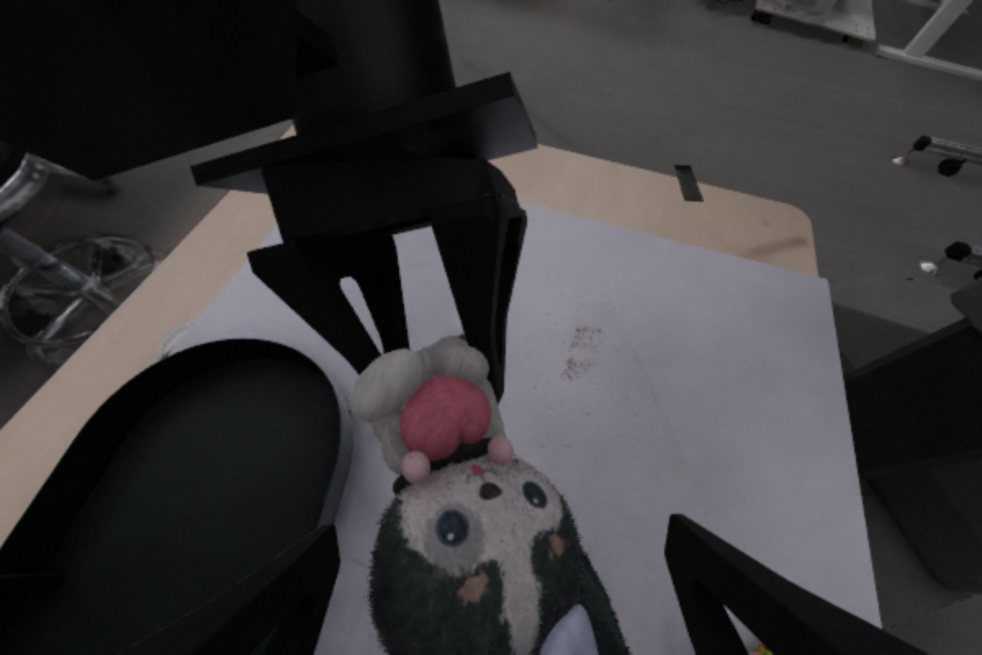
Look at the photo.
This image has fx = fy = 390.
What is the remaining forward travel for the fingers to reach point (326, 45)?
2.4 centimeters from the fingertips.

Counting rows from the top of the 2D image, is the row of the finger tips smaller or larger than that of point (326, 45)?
The row number is larger for the finger tips.

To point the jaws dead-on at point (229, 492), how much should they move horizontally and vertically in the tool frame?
The alignment correction needed for point (229, 492) in the gripper's own frame is 17.0 centimeters to the left and 8.4 centimeters down.

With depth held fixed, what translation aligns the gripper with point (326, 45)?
Move the gripper 4.1 centimeters to the left and 12.1 centimeters up.

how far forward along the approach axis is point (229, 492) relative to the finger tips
Still 12.2 centimeters.

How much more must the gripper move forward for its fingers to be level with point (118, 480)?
Point (118, 480) is 12.5 centimeters ahead.

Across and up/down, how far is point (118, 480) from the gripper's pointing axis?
The alignment correction needed for point (118, 480) in the gripper frame is 24.0 centimeters to the left and 7.7 centimeters down.

